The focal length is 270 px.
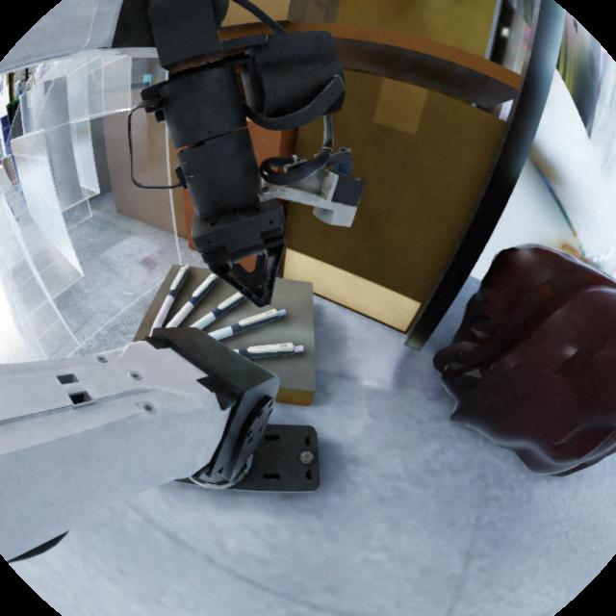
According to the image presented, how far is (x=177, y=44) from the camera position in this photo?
3.38 inches

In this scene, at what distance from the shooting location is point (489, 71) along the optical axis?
149 millimetres

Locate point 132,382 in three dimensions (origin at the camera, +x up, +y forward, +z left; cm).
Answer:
(-2.8, 8.5, 6.6)

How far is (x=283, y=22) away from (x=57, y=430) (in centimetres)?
39.6

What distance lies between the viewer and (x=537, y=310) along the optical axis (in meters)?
0.21

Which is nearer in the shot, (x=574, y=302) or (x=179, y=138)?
(x=179, y=138)

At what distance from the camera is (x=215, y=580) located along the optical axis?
5.84 inches

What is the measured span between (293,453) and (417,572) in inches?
7.68

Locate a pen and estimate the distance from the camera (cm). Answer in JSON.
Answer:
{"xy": [247, 325], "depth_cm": 31.4}

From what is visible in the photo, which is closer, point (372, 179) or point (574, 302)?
point (574, 302)

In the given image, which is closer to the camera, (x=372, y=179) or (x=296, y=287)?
(x=372, y=179)

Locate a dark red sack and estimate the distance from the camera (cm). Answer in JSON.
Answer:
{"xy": [535, 313], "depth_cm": 21.4}

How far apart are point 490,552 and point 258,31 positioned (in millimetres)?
685

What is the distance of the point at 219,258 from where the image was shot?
0.19m

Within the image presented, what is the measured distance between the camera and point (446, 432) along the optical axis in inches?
11.56

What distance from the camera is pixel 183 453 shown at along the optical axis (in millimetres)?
96

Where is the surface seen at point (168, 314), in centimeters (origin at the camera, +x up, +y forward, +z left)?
(-0.8, 31.6, 17.8)

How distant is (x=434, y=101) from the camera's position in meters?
0.20

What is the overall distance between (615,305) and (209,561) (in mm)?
451
